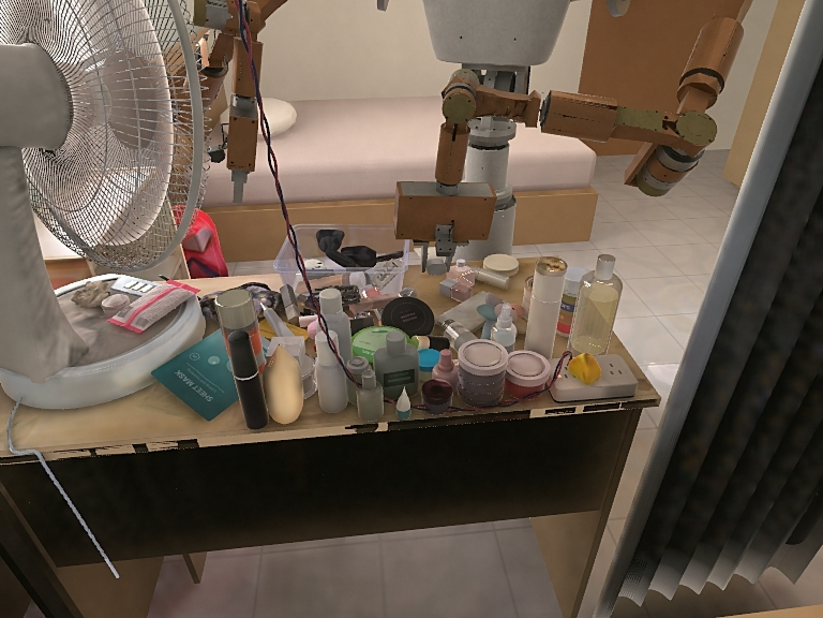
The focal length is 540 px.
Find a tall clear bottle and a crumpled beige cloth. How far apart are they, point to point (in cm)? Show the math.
Tall clear bottle: at (596, 322), depth ≈ 83.2 cm
Crumpled beige cloth: at (96, 294), depth ≈ 91.4 cm
Gap across the image ≈ 81.8 cm
Depth gap = 91.4 - 83.2 = 8.2 cm
Distance = √(gap across the image² + depth gap²) = √(81.8² + 8.2²) = 82.2 cm
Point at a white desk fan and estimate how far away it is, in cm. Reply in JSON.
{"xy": [54, 351], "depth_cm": 77.9}
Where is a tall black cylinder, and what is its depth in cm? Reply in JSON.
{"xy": [257, 406], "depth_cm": 74.1}
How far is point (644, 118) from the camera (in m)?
0.760
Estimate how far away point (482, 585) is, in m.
1.303
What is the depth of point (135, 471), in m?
0.807
